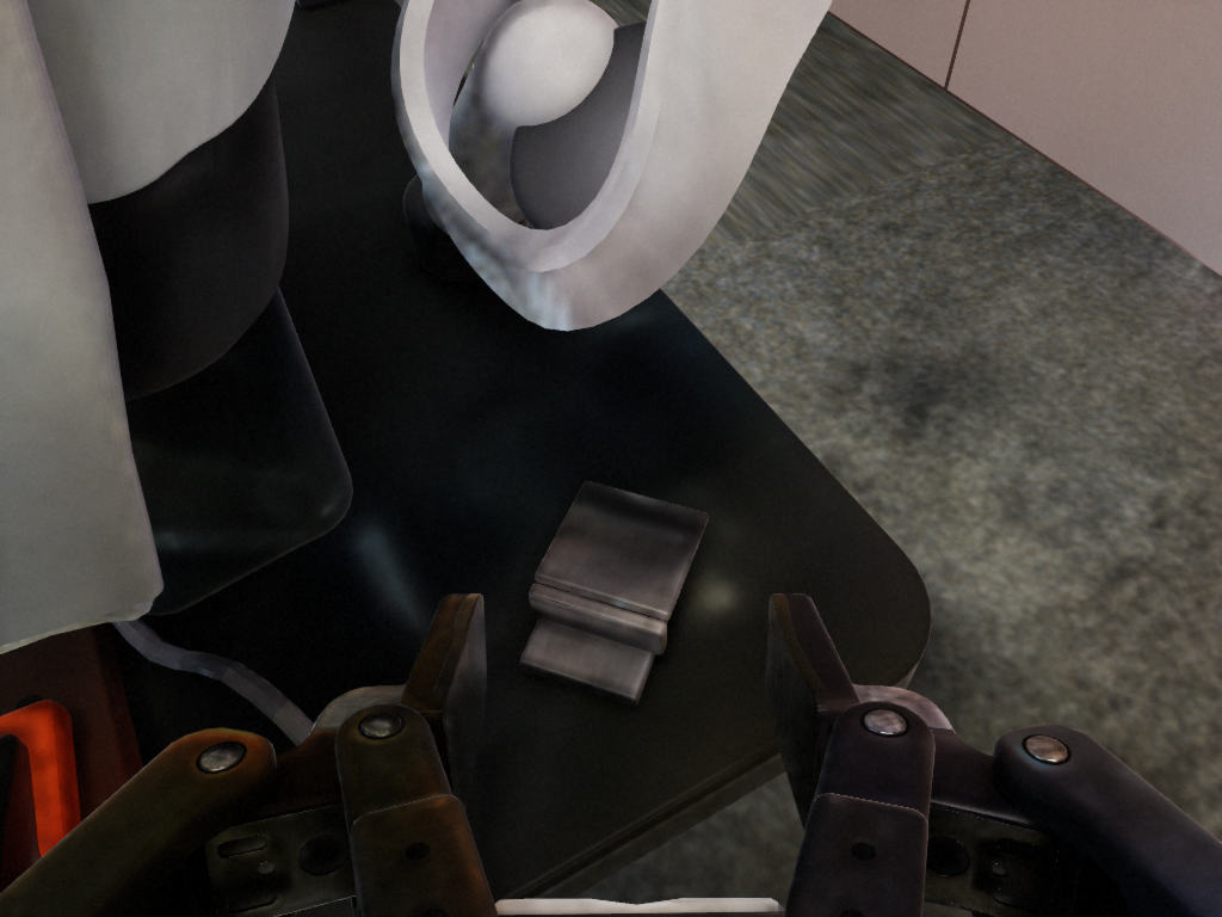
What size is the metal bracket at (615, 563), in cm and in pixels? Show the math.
Physical size: about 4.9 cm
Endpoints: (574, 687), (639, 494)
Size in pixels = sqrt((639 - 574)^2 + (687 - 494)^2) = 204 px
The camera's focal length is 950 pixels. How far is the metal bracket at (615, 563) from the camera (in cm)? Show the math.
Distance = focal length * physical size / size in pixels = 950 * 4.9 / 204 = 22.8 cm
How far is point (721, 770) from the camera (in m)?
0.199
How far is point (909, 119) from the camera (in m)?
1.719
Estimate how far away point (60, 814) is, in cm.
17.7
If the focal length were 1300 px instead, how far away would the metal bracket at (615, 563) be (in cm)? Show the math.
Distance = focal length * physical size / size in pixels = 1300 * 4.9 / 204 = 31.2 cm
